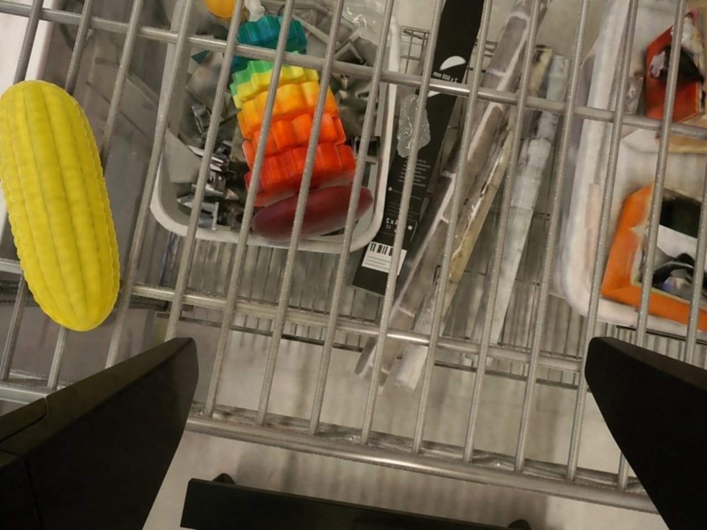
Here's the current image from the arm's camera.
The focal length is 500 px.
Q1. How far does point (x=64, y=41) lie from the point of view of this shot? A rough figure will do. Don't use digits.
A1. fifty-two centimetres

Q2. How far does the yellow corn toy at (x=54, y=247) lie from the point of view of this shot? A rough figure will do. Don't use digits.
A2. seventeen centimetres

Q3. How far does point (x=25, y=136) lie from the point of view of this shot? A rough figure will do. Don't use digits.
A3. seventeen centimetres

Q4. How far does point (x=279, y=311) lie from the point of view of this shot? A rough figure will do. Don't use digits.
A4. nineteen centimetres

